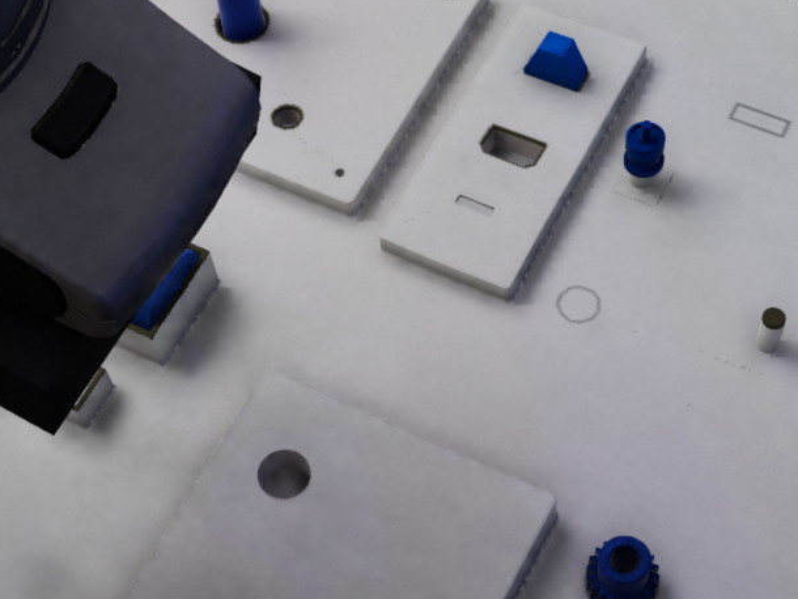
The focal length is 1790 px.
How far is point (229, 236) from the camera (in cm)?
64.1
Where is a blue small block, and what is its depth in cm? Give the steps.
Location: (571, 72)
Endpoints: (533, 51), (587, 69)
Size in the image = √((587 − 533)² + (69 − 51)²) = 57 px
True size ≈ 2.2 cm
Distance from the camera = focal length × true size / size in the image = 1790 × 2.2 / 57 = 69.1 cm
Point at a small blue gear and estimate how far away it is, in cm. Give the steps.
Location: (636, 569)
Endpoints: (586, 576), (659, 576)
Size in the image = 659 − 586 = 73 px
True size ≈ 2.2 cm
Distance from the camera = focal length × true size / size in the image = 1790 × 2.2 / 73 = 53.9 cm
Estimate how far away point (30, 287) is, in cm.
36.2
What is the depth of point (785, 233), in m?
0.62
